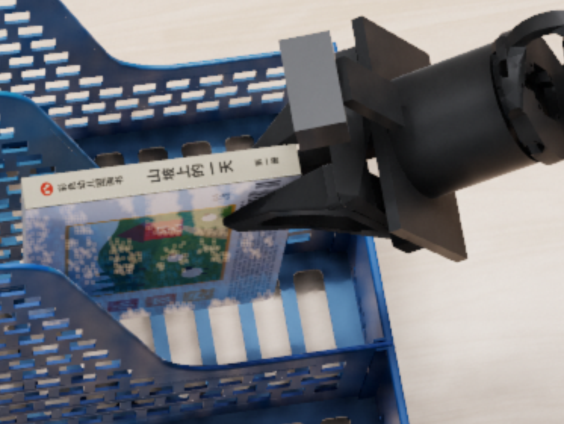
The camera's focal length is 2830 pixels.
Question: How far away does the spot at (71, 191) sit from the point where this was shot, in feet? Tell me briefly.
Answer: Around 4.1 ft.

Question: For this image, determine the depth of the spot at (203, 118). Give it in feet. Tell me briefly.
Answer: Somewhere near 5.0 ft.

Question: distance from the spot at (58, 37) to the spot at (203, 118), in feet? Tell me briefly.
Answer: Estimated: 0.5 ft.

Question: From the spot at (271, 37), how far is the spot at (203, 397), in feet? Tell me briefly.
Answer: Around 0.8 ft, point to point.

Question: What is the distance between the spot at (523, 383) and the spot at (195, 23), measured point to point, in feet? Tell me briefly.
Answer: 0.9 ft or so.

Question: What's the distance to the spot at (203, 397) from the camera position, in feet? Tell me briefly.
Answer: Close to 4.8 ft.

